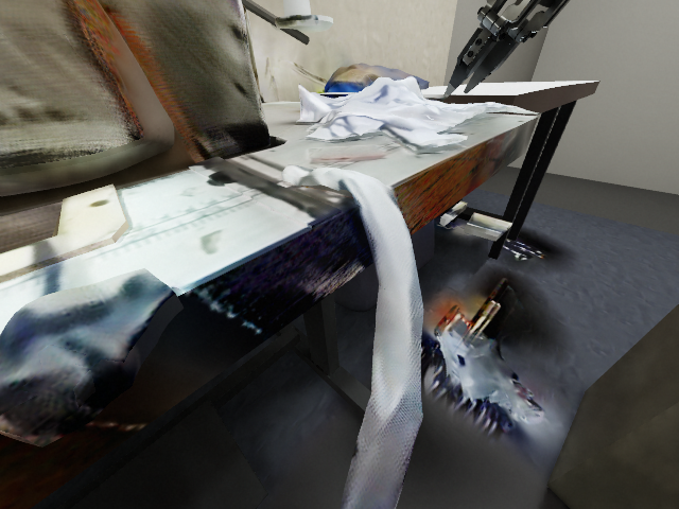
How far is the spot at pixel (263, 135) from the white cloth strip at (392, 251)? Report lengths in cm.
16.1 cm
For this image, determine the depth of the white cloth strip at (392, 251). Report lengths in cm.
10.7 cm
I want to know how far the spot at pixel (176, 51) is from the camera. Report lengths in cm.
14.7 cm
